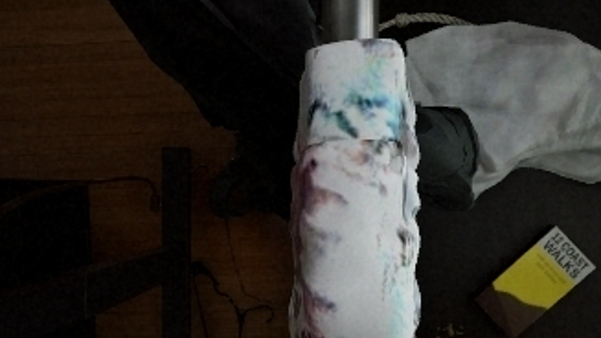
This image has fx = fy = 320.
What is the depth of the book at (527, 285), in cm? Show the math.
Real size ≈ 17.2 cm
Edges: (492, 317), (573, 244)
Size in the image = √((573 − 492)² + (317 − 244)²) = 109 px
Distance = focal length × real size ÷ size in the image = 320 × 17.2 ÷ 109 = 50.5 cm
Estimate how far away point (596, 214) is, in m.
0.513
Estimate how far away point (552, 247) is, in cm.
49.6
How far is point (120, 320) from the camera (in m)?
1.012
